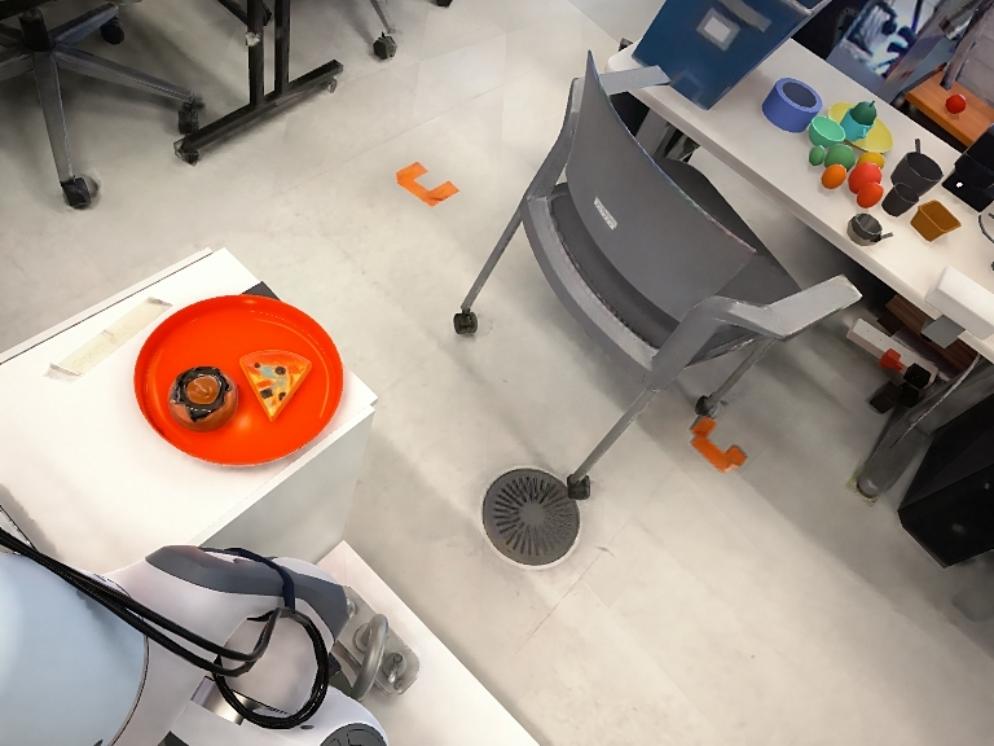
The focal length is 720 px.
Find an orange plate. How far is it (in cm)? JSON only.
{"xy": [259, 317], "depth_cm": 72.5}
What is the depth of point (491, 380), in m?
1.758
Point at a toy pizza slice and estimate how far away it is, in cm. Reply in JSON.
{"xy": [275, 377], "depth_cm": 67.5}
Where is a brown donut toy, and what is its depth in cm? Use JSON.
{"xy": [205, 399], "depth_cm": 63.9}
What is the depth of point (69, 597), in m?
0.339
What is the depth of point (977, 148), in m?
1.558
